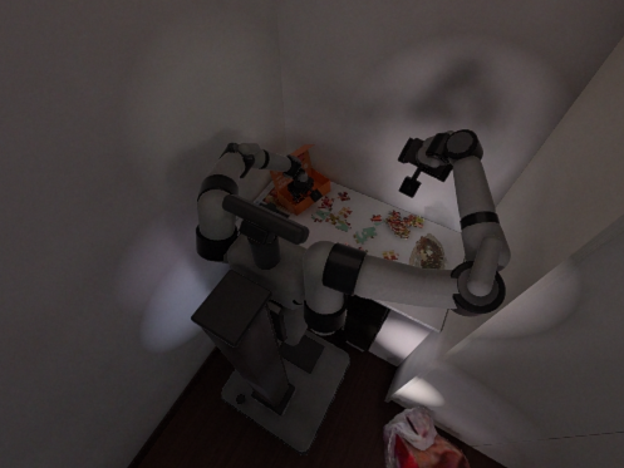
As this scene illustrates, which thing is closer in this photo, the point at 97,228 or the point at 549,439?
the point at 97,228

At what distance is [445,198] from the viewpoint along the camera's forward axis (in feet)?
4.032

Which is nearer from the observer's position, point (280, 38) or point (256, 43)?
point (256, 43)

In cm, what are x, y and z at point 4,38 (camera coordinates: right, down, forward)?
(-48.1, -30.7, 48.9)

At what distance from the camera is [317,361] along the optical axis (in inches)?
60.54

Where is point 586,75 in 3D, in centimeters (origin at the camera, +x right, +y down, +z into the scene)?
(66.4, -38.2, 75.6)

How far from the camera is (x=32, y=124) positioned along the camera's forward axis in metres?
0.567

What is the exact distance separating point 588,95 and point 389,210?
75.6 cm

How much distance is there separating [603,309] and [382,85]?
83.2 centimetres

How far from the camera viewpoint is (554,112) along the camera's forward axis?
33.16 inches

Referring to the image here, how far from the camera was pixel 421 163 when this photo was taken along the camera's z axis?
2.532 ft

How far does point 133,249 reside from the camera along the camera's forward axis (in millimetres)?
900

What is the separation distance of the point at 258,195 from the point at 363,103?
1.971 ft

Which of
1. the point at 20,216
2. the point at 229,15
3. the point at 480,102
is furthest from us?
the point at 480,102

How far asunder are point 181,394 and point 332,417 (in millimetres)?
757

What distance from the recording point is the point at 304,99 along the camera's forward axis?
1.223 m

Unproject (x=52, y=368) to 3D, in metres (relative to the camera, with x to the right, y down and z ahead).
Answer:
(-0.680, 0.352, 0.821)

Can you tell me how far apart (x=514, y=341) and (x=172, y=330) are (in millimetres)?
1161

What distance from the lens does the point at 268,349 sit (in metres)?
0.809

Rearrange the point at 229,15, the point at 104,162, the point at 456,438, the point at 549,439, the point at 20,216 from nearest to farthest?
1. the point at 20,216
2. the point at 104,162
3. the point at 229,15
4. the point at 549,439
5. the point at 456,438

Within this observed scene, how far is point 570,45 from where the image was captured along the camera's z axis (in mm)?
732

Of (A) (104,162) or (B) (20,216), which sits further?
(A) (104,162)

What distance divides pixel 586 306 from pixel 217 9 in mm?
1049
